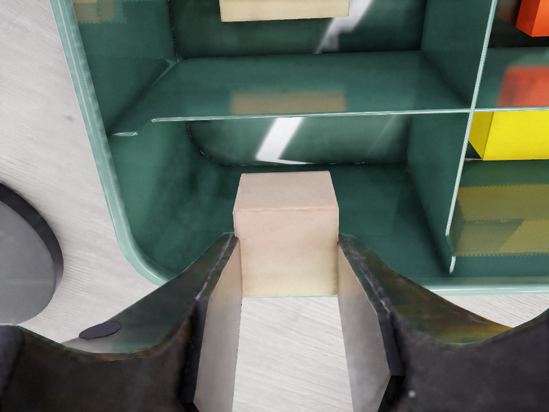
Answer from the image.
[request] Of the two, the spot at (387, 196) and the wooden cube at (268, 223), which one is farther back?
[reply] the spot at (387, 196)
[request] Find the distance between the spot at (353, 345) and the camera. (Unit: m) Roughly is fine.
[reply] It's about 0.11 m away.
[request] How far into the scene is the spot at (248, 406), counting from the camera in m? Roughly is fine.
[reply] Roughly 0.36 m.
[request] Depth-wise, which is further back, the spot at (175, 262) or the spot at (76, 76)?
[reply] The spot at (175, 262) lies farther out.
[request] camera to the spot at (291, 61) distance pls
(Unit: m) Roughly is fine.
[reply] It's roughly 0.20 m from the lens.
